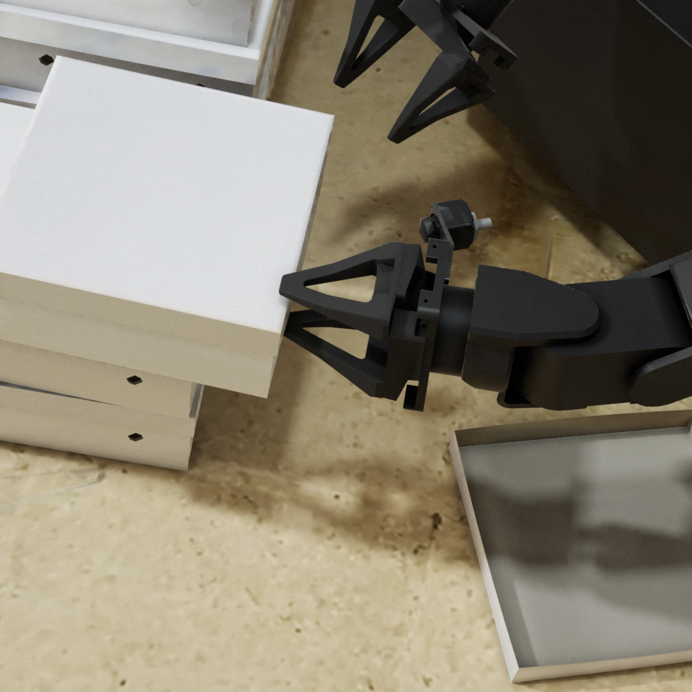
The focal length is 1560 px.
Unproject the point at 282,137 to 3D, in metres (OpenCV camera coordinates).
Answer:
(-0.044, -0.144, 1.074)

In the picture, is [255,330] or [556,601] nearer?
[255,330]

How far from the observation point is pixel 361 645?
110.5cm

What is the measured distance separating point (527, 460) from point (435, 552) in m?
0.12

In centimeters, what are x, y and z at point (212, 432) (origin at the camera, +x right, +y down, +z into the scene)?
(-10.3, 6.7, 119.5)

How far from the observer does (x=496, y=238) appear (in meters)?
1.35

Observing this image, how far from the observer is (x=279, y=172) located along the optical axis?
1.05 meters

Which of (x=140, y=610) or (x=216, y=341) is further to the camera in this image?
(x=140, y=610)

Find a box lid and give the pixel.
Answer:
(616, 550)

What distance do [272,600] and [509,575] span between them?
178 mm

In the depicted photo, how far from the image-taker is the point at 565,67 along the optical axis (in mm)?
1269

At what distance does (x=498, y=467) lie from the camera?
120.9 centimetres

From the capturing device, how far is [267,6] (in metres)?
1.15

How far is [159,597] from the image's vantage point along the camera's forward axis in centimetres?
110.7

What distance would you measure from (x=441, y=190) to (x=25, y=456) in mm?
448

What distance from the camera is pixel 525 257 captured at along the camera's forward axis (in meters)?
1.34

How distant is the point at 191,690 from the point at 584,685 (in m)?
0.28

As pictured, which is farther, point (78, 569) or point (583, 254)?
point (583, 254)
